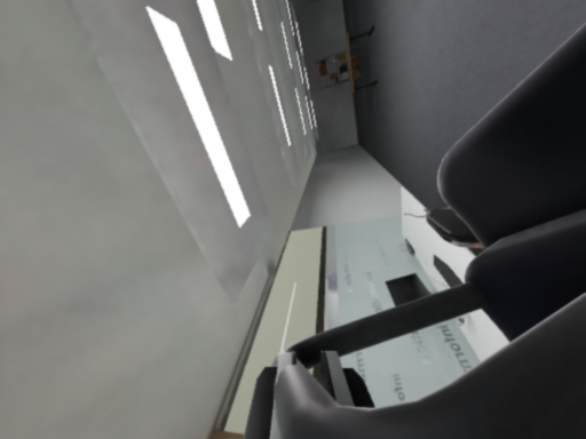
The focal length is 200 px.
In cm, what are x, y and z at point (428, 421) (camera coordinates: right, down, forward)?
(1.6, 2.4, 2.4)

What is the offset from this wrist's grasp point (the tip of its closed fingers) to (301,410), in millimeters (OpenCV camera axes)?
(-4, -26, -41)

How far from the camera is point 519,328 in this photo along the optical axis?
0.094 metres

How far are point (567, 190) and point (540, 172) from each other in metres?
0.013

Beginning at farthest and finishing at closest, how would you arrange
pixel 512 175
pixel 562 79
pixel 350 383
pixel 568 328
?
pixel 512 175, pixel 562 79, pixel 350 383, pixel 568 328

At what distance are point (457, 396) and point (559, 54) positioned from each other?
157 mm

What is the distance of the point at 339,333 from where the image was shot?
0.107 meters

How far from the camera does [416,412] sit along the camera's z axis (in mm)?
25

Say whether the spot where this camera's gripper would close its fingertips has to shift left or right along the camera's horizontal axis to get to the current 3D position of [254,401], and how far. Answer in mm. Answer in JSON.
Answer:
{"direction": "left", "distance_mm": 17}

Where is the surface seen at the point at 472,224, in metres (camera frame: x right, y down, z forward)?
(0.127, 0.004, 0.139)

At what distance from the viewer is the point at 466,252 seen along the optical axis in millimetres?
1458

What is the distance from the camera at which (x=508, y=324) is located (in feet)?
0.319

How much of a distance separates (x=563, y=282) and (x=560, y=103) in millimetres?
80

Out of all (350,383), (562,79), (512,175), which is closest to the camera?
(350,383)

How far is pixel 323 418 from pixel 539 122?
0.153m

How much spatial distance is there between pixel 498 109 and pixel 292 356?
0.171 m

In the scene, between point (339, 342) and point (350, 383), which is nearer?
point (350, 383)

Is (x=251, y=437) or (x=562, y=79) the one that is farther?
(x=562, y=79)

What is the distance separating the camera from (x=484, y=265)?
4.08 inches

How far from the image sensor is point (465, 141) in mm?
132

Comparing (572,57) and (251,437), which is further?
(572,57)

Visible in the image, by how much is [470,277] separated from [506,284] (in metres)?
0.018

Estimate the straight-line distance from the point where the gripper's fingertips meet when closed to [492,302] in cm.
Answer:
10.0

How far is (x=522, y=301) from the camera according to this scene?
0.088 m

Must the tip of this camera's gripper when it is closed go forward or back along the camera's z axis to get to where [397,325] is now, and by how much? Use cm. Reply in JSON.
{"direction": "forward", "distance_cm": 2.6}

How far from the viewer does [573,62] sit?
8.4 centimetres

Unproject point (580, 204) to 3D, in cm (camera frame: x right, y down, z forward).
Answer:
(13.3, -0.7, 9.1)
